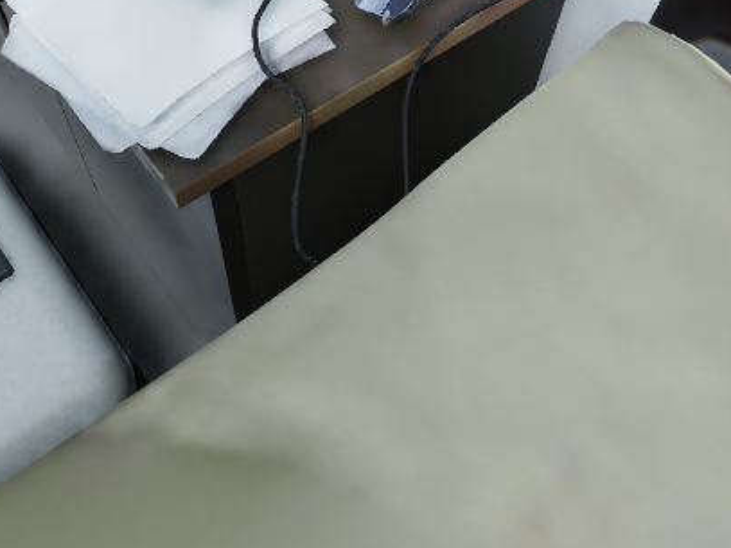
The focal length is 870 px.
Depth-wise, which is further back, the white paper located at <103, 128> or the spot at <264, 439>?
Answer: white paper located at <103, 128>
Is the spot at <18, 333> or the spot at <281, 441> the nearer one?
Answer: spot at <281, 441>
Estimate the extra distance from the camera to the spot at <236, 272> compared with the spot at <534, 351>. Use cm.
Answer: 25.1
Measure the straight-line distance from the spot at <464, 13> to the white paper located at <103, 128>. Use cm.
Answer: 22.9
Tell me if the spot at <654, 494> is farther away than the spot at <464, 13>. Yes or no?
Answer: no
